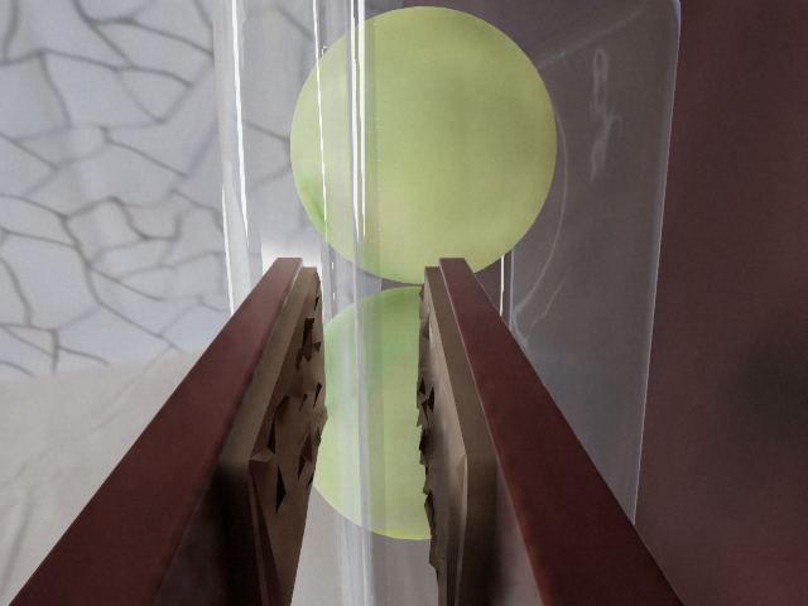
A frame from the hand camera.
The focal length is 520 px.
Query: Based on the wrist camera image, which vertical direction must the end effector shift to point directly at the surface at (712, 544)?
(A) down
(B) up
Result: (A) down
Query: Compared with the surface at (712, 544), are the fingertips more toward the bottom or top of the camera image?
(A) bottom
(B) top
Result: (B) top
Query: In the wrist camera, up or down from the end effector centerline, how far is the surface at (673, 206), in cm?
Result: Up: 1.0 cm
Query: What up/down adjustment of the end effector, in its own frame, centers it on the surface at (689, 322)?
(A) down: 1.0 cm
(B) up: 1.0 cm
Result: (A) down: 1.0 cm
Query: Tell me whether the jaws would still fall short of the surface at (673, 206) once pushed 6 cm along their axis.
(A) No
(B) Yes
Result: (A) No
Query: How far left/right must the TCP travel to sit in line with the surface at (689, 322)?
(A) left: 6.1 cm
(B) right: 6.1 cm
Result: (B) right: 6.1 cm
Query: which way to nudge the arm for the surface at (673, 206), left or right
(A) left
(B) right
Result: (B) right
